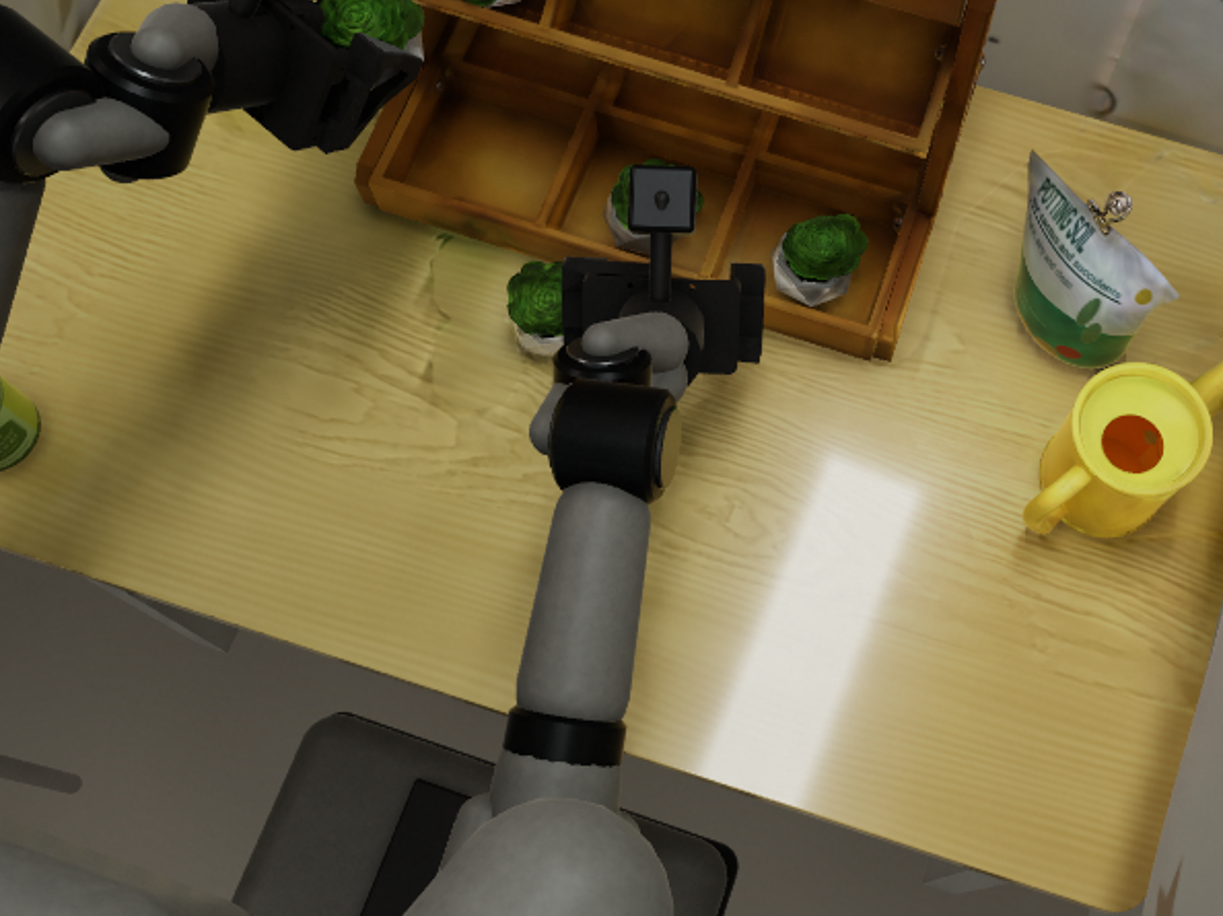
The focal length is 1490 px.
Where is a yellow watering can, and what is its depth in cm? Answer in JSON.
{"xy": [1108, 445], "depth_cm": 112.5}
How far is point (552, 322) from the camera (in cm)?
110.2
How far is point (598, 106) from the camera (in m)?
1.171
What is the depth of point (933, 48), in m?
1.010
